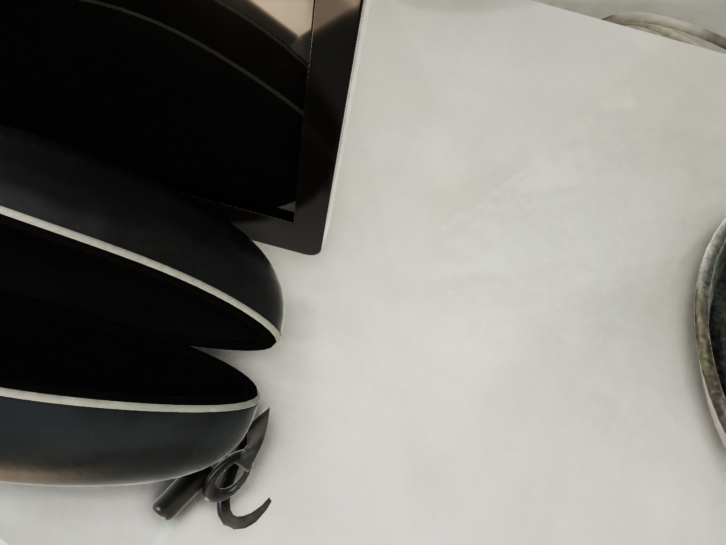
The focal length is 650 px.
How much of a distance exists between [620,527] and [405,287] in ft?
0.356

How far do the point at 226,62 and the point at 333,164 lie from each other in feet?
0.119

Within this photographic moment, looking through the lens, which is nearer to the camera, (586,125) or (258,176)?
(258,176)

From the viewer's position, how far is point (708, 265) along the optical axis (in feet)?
0.807

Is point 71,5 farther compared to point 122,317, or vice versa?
point 122,317

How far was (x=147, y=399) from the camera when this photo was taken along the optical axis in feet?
0.528

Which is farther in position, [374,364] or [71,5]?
[374,364]

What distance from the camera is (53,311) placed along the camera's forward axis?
0.204 metres

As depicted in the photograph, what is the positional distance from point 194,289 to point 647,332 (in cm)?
17.4

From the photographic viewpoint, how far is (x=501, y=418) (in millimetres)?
224

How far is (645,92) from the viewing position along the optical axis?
12.07 inches

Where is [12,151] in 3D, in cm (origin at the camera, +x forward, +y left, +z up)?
(16.1, 8.7, 3.0)

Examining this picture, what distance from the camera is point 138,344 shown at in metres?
0.205

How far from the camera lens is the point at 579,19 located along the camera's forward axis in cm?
32.4

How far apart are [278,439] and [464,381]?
0.068 meters

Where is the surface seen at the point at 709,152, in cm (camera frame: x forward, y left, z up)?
(29.4, -15.8, 5.5)

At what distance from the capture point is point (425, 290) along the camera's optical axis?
24.3cm
